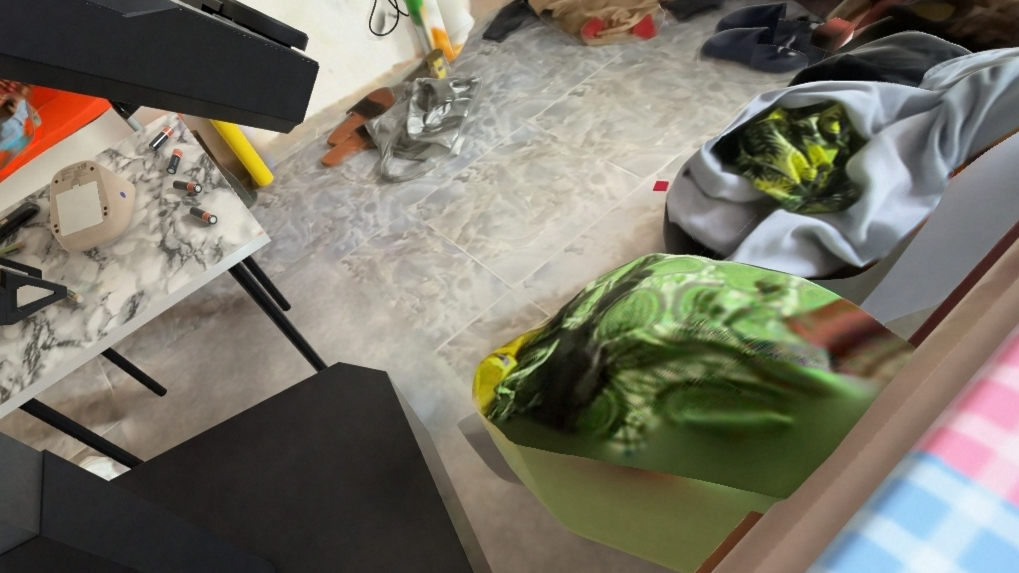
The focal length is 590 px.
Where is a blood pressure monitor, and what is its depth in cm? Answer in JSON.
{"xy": [120, 203], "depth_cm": 88.3}
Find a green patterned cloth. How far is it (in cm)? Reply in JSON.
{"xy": [617, 427], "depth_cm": 57.9}
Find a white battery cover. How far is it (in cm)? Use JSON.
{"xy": [77, 202], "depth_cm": 87.0}
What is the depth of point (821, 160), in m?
0.779
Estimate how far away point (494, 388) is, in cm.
73.8
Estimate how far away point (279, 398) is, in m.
0.907
